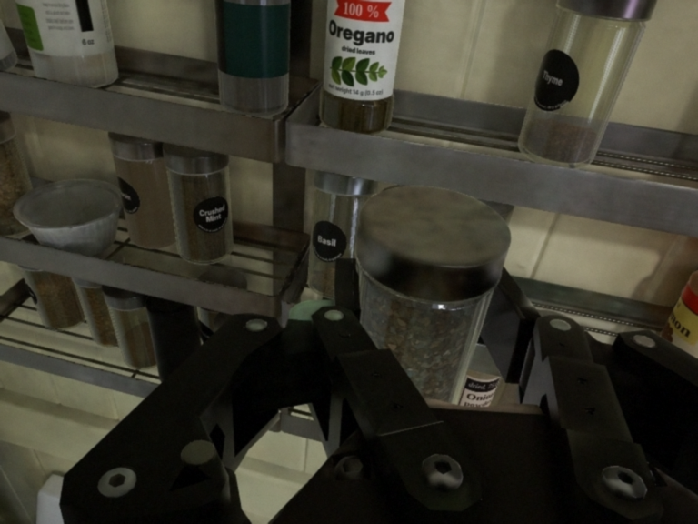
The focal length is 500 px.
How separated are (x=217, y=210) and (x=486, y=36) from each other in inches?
8.37

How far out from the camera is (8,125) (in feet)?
1.17

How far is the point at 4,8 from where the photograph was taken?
0.36 m

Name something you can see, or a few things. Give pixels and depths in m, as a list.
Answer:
- jar (195, 209): 0.355 m
- round grey container (72, 223): 0.413 m

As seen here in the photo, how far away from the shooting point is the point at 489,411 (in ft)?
0.33

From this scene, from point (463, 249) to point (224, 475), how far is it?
0.08 metres

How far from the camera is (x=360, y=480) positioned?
8.0cm

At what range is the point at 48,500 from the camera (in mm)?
740

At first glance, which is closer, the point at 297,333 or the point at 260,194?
the point at 297,333

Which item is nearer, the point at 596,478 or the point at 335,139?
the point at 596,478

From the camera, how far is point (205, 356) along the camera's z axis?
104 millimetres

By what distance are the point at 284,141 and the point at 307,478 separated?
18.31 inches

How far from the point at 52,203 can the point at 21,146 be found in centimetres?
7.2

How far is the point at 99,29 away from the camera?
1.025 ft

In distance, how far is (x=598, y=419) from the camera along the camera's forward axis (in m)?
0.09

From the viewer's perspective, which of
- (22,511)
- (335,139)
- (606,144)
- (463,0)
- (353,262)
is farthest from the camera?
(22,511)

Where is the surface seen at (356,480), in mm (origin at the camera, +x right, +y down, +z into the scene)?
(1, 35, 80)

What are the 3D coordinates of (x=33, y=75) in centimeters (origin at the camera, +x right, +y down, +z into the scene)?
(-24.3, -14.4, 38.4)
